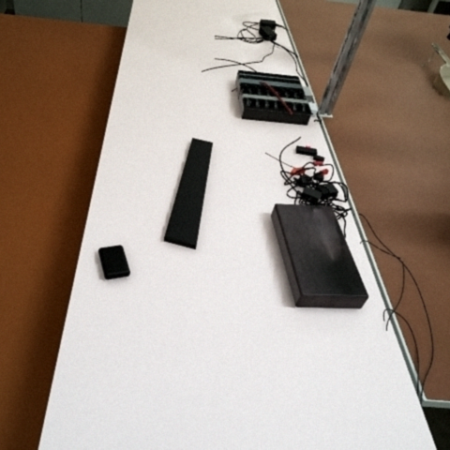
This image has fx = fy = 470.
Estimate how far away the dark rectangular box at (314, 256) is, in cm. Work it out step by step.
Physical size ≈ 16.7 cm
Endpoints: (284, 265), (348, 247)
Size in the image = √((348 − 284)² + (265 − 247)²) = 66 px
Distance from the camera = focal length × physical size / size in the image = 470 × 16.7 / 66 = 118.9 cm
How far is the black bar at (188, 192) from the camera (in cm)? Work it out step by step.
Physical size ≈ 7.5 cm
Endpoints: (177, 189), (204, 196)
Size in the image = √((204 − 177)² + (196 − 189)²) = 28 px
Distance from the camera = focal length × physical size / size in the image = 470 × 7.5 / 28 = 125.9 cm
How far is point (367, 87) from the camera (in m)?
1.871
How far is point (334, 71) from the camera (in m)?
1.587
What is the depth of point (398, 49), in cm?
217.5
